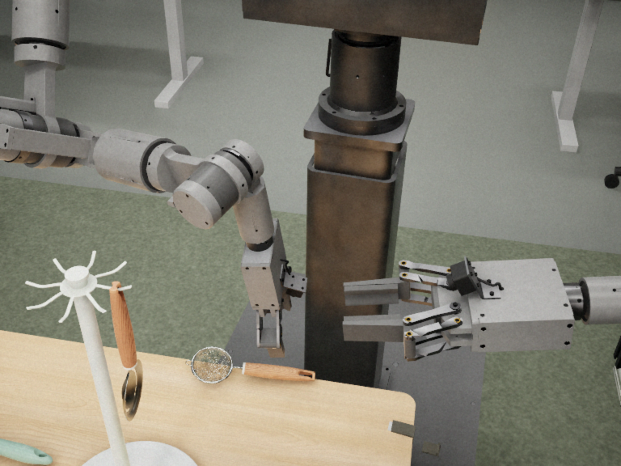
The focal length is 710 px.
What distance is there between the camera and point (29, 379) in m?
1.182

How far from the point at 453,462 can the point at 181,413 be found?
55.1 cm

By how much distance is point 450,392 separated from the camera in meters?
1.493

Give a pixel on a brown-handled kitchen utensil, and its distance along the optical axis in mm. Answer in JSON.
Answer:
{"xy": [128, 400], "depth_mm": 859}

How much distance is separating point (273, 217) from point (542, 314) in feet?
6.810

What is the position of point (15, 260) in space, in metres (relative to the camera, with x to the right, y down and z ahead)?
(-1.030, 0.095, 2.470)

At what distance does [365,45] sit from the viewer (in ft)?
3.376

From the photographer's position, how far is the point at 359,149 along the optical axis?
1063 mm

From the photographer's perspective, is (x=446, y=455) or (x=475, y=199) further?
(x=475, y=199)

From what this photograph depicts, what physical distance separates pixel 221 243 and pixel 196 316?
382 mm

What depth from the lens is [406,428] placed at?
111.0cm

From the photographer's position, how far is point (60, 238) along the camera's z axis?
257.4 centimetres

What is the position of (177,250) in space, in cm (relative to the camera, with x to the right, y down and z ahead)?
(-47.6, 6.2, 252.9)

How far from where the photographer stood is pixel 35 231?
260.2 centimetres

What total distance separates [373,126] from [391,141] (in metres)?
0.034

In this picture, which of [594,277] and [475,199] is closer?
[594,277]

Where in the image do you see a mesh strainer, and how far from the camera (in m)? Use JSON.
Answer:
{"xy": [246, 368], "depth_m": 1.173}

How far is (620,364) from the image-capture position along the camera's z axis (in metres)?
2.059

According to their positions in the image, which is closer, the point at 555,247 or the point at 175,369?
the point at 175,369
